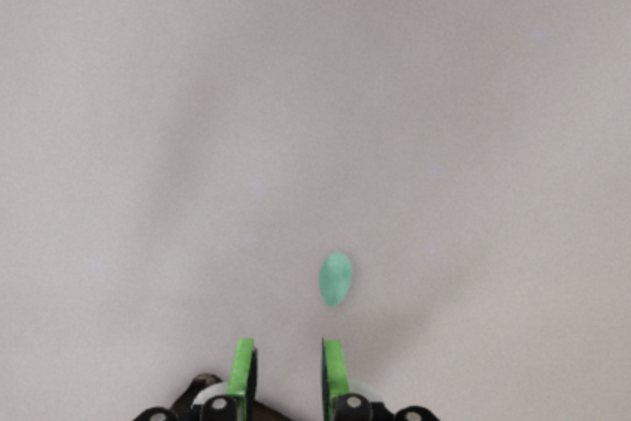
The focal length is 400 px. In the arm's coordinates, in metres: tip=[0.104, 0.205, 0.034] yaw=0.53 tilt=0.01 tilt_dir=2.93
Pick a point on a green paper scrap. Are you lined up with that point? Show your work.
Green paper scrap: at (333, 293)
Where the gripper would land: (293, 314)
Offset right in the image ~ 0.021 m
Offset up in the image ~ 0.014 m
Image right, in the arm's axes = (cos(yaw), sin(yaw)) = (cos(0.53), sin(0.53)) = (0.863, 0.506)
Image up, in the arm's axes = (-sin(yaw), cos(yaw)) = (-0.506, 0.863)
Move = offset right * image right + offset up * image up = 0.021 * (0.863, 0.506) + 0.014 * (-0.506, 0.863) = (0.011, 0.023) m
Target = tip + move = (0.104, 0.205) + (0.011, 0.023) = (0.115, 0.228) m
Distance to move = sqrt(0.011**2 + 0.023**2) = 0.025 m
Lined up (within 0.02 m)? 0.025 >= 0.02, so no
